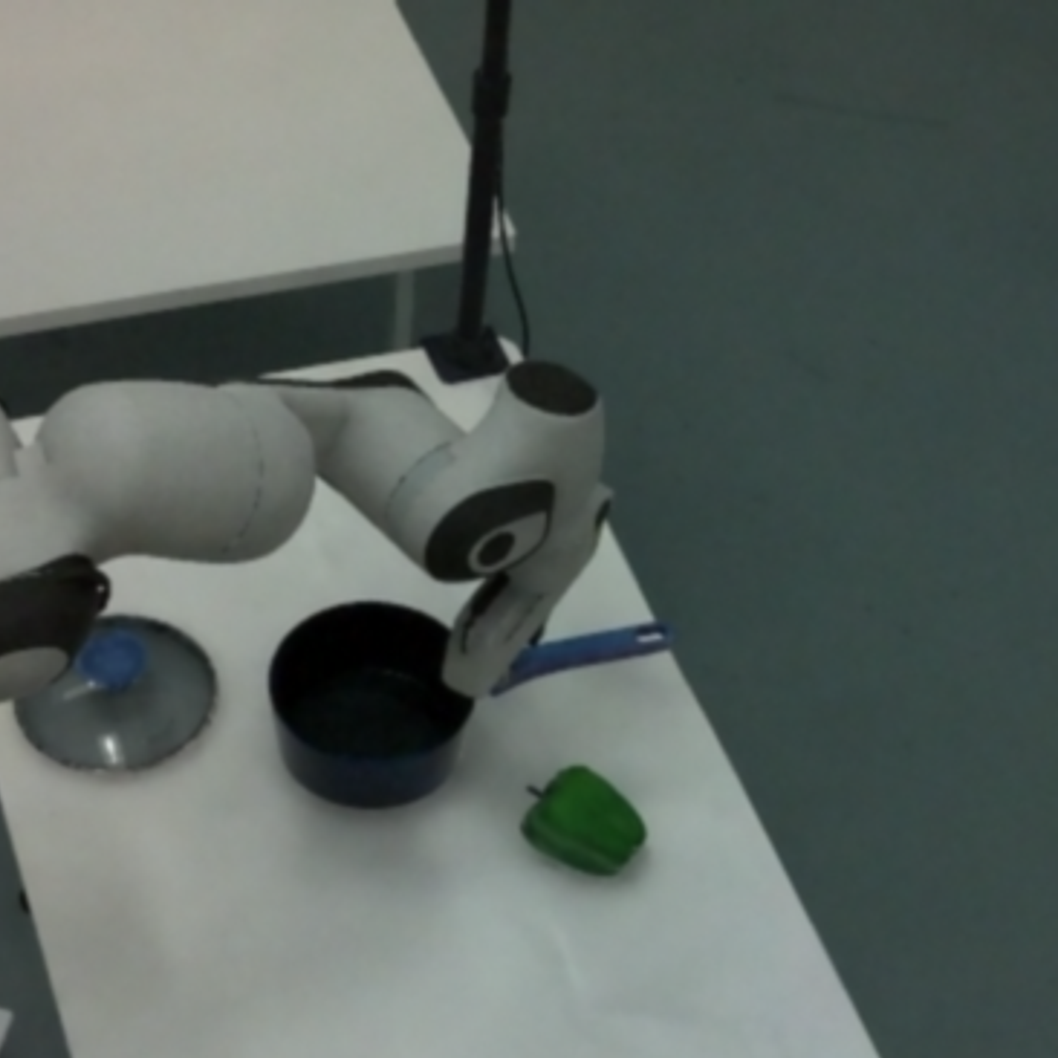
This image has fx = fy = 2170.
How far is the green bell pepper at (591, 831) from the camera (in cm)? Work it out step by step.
Physical size ≈ 10.6 cm
Edges: (531, 786), (629, 859)
Size in pixels = √((629 − 531)² + (859 − 786)²) = 122 px
Distance = focal length × physical size ÷ size in pixels = 2170 × 10.6 ÷ 122 = 188.5 cm
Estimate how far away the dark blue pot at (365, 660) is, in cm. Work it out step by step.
Physical size ≈ 18.4 cm
Edges: (371, 601), (371, 808)
Size in pixels = 808 − 601 = 207 px
Distance = focal length × physical size ÷ size in pixels = 2170 × 18.4 ÷ 207 = 192.9 cm
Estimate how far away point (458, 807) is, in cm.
185.8
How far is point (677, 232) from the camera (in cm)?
350.6
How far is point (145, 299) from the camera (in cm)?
218.8
